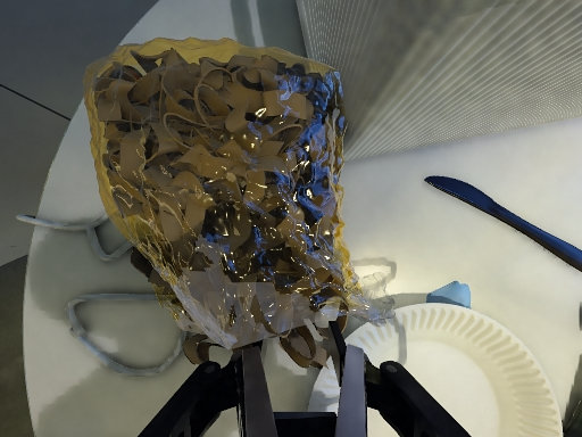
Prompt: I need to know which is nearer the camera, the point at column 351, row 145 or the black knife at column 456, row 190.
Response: the point at column 351, row 145

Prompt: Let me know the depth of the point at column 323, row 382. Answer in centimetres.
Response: around 17.6 centimeters

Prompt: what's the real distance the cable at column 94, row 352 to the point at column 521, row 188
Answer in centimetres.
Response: around 45.6 centimeters

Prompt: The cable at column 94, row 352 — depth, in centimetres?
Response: around 18.6 centimeters

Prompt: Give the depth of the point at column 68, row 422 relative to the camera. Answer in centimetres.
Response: around 18.7 centimeters

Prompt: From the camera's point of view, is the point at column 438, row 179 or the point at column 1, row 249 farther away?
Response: the point at column 1, row 249

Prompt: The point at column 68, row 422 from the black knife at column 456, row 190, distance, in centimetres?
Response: around 44.4 centimeters

